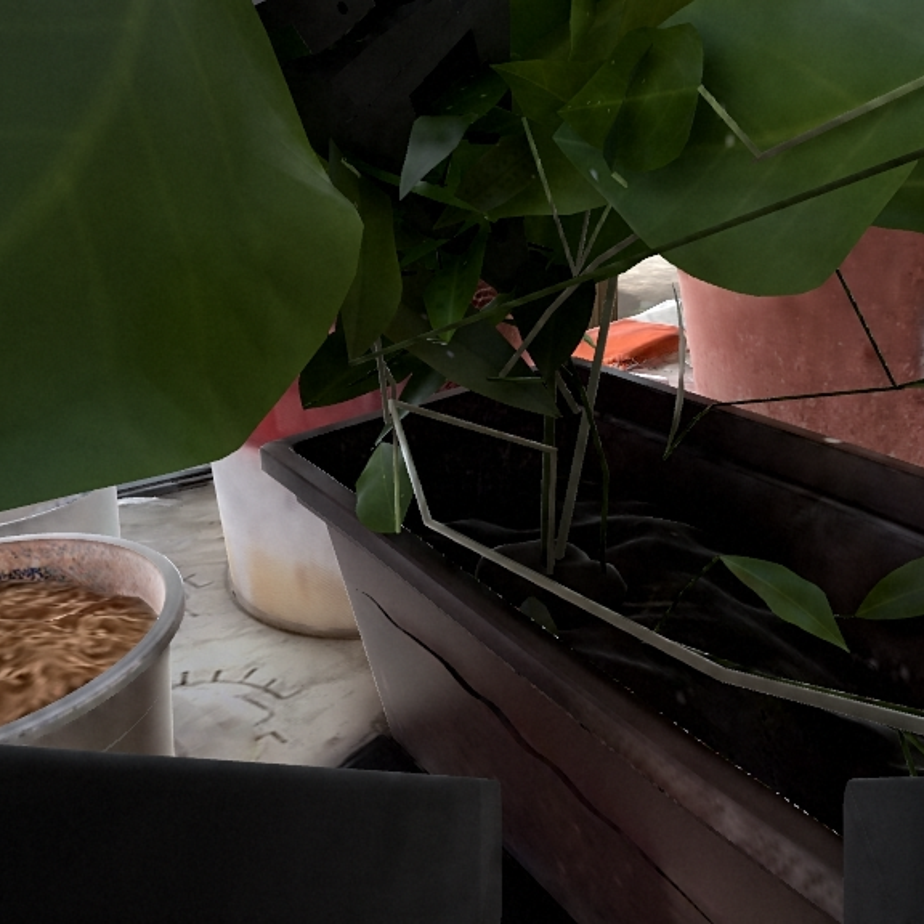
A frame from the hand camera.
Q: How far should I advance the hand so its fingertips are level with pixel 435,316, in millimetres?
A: 155 mm.
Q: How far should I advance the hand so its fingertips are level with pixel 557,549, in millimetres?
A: 240 mm.
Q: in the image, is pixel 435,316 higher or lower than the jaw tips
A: Higher.
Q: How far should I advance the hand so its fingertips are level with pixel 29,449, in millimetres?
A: 15 mm.
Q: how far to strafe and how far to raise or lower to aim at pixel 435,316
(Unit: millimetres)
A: 46 mm to the left, then 70 mm up.
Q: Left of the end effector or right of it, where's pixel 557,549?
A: Left.
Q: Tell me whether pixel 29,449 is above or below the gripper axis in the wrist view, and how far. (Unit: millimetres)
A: 36 mm up.
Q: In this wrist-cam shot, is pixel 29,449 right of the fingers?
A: No.
